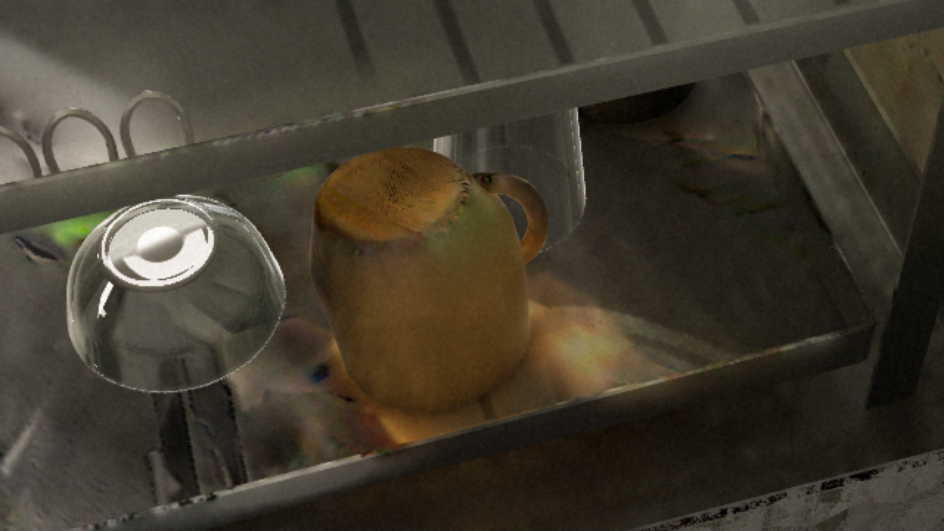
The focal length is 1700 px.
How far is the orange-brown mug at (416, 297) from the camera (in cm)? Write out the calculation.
Real span ≈ 10.7 cm
Edge pixels: (396, 408), (442, 155)
Span in the image = √((442 − 396)² + (408 − 155)²) = 257 px
Depth = focal length × real span / span in the image = 1700 × 10.7 / 257 = 70.8 cm
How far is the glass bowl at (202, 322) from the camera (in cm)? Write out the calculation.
Real span ≈ 9.2 cm
Edge pixels: (66, 316), (281, 273)
Span in the image = √((281 − 66)² + (316 − 273)²) = 219 px
Depth = focal length × real span / span in the image = 1700 × 9.2 / 219 = 71.4 cm
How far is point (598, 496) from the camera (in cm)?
71.1
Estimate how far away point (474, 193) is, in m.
0.671
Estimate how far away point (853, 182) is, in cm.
80.6
